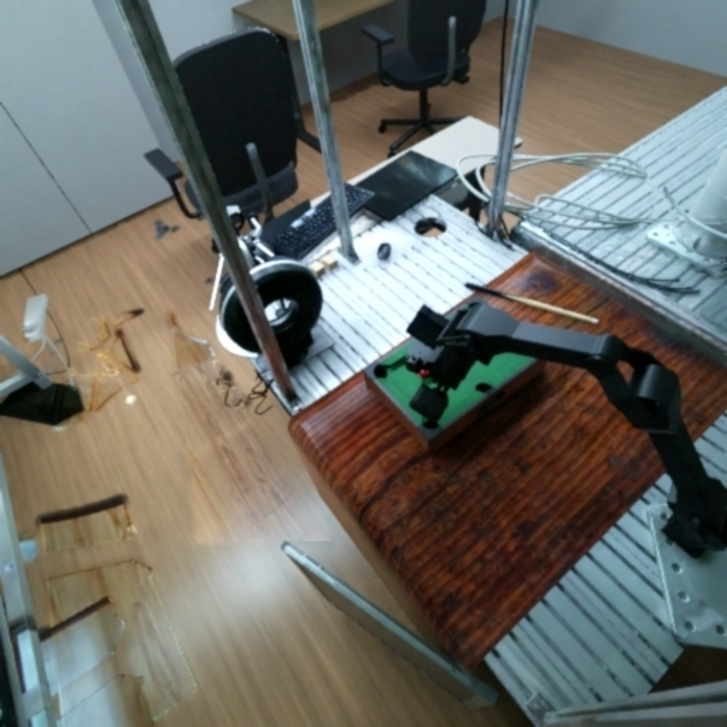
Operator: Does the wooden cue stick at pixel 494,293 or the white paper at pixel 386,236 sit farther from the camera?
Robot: The white paper.
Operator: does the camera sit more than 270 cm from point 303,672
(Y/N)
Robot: N.
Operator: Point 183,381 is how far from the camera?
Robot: 214 cm.
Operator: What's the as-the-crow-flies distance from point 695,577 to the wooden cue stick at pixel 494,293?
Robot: 73 cm.
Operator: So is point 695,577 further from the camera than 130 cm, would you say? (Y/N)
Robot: N.
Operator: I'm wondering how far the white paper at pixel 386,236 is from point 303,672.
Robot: 134 cm.
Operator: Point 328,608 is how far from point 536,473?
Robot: 92 cm.
